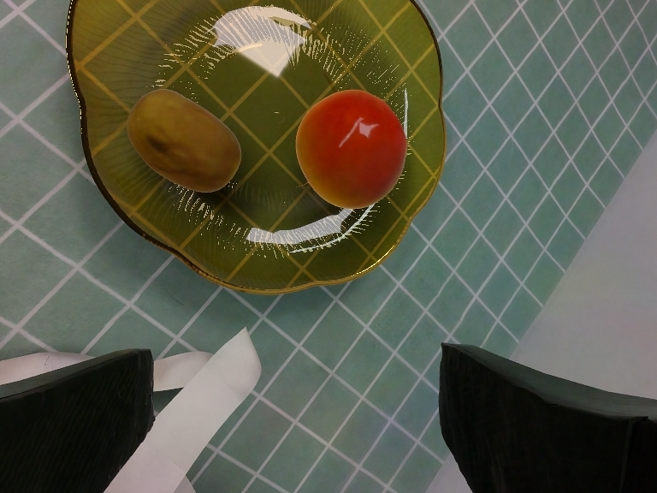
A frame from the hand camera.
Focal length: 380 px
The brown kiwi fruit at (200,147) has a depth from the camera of 0.21 metres.
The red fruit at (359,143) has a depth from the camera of 0.22 metres.
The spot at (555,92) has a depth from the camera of 0.39 metres.
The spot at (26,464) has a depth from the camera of 0.07 metres.
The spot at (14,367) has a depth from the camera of 0.22 metres.
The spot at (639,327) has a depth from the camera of 0.33 metres.
